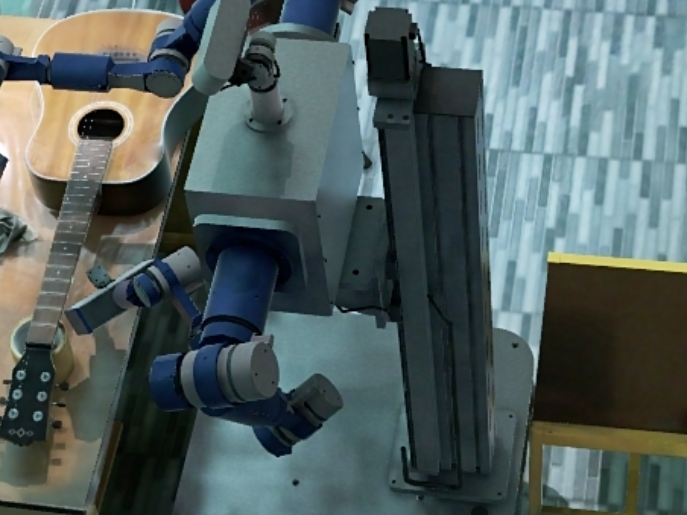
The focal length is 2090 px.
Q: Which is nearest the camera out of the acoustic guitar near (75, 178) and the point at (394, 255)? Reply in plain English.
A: The point at (394, 255) is closer to the camera.
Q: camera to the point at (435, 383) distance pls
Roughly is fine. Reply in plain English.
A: Somewhere near 11 feet.
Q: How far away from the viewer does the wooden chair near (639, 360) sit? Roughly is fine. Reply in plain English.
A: 11 feet from the camera.
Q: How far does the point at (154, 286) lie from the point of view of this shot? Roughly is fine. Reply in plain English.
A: Around 10 feet.
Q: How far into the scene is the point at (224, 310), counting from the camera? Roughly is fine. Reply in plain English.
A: Estimated at 9 feet.
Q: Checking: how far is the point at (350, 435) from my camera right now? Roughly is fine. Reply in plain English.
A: I'd say 11 feet.
